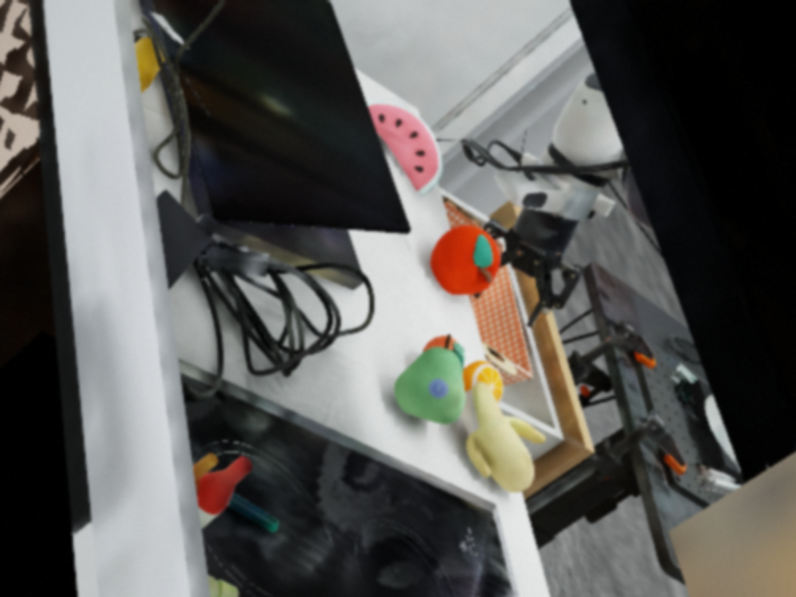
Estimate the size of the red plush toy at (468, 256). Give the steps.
Physical size: about 8.4 cm
Opposite edges: (440, 285), (490, 236)
Size in pixels = sqrt((490 - 440)^2 + (285 - 236)^2) = 70 px
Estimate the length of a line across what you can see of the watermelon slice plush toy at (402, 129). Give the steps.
Physical size: about 12.3 cm
Opposite edges: (383, 99), (437, 182)
Size in pixels = sqrt((437 - 383)^2 + (182 - 99)^2) = 99 px
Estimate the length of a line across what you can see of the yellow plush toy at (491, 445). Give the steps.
Physical size: about 7.2 cm
Opposite edges: (474, 464), (516, 418)
Size in pixels = sqrt((516 - 474)^2 + (464 - 418)^2) = 62 px
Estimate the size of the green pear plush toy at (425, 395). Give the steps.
Physical size: about 8.2 cm
Opposite edges: (404, 411), (464, 368)
Size in pixels = sqrt((464 - 404)^2 + (411 - 368)^2) = 74 px
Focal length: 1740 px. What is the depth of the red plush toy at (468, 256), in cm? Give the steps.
Depth = focal length * physical size / size in pixels = 1740 * 8.4 / 70 = 208.8 cm
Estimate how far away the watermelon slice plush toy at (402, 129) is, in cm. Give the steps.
Depth = focal length * physical size / size in pixels = 1740 * 12.3 / 99 = 216.2 cm
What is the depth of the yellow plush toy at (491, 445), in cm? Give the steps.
Depth = focal length * physical size / size in pixels = 1740 * 7.2 / 62 = 202.1 cm
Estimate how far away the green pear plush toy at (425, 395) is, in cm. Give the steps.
Depth = focal length * physical size / size in pixels = 1740 * 8.2 / 74 = 192.8 cm
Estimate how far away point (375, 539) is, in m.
1.69
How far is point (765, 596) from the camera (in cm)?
93.0
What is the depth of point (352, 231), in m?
2.01
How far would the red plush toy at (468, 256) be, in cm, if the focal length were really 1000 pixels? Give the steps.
Depth = focal length * physical size / size in pixels = 1000 * 8.4 / 70 = 120.0 cm
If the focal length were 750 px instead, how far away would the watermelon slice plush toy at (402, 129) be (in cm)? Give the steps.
Depth = focal length * physical size / size in pixels = 750 * 12.3 / 99 = 93.2 cm
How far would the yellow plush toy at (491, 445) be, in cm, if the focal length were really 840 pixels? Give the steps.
Depth = focal length * physical size / size in pixels = 840 * 7.2 / 62 = 97.5 cm
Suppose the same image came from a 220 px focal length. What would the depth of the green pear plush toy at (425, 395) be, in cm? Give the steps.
Depth = focal length * physical size / size in pixels = 220 * 8.2 / 74 = 24.4 cm
